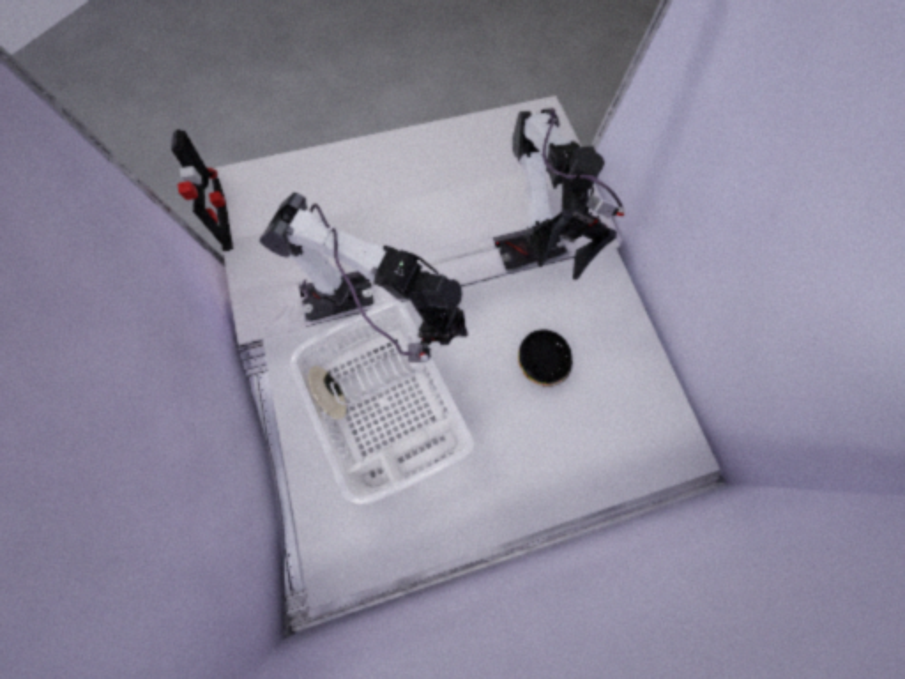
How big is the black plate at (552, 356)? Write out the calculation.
True size ≈ 15.4 cm
Edges: (546, 328), (546, 383)
Apparent size = 383 − 328 = 55 px
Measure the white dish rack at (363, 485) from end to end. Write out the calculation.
True size ≈ 42.8 cm
Edges: (336, 325), (415, 482)
Apparent size = √((415 − 336)² + (482 − 325)²) = 176 px
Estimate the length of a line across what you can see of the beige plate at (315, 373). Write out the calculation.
True size ≈ 14.7 cm
Edges: (311, 369), (343, 416)
Apparent size = √((343 − 311)² + (416 − 369)²) = 57 px
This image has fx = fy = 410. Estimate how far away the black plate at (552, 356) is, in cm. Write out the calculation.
Distance = focal length × true size ÷ apparent size = 410 × 15.4 ÷ 55 = 114.8 cm
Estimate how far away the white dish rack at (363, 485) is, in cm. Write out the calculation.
Distance = focal length × true size ÷ apparent size = 410 × 42.8 ÷ 176 = 99.7 cm
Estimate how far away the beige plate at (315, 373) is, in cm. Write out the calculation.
Distance = focal length × true size ÷ apparent size = 410 × 14.7 ÷ 57 = 105.7 cm
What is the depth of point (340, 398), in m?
1.094
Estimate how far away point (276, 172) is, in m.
1.308
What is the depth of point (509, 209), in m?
1.303
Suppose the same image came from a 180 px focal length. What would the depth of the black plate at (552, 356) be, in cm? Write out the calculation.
Distance = focal length × true size ÷ apparent size = 180 × 15.4 ÷ 55 = 50.4 cm
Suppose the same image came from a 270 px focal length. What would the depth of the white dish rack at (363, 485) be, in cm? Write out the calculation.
Distance = focal length × true size ÷ apparent size = 270 × 42.8 ÷ 176 = 65.7 cm
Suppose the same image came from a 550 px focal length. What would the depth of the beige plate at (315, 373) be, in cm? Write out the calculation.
Distance = focal length × true size ÷ apparent size = 550 × 14.7 ÷ 57 = 141.8 cm
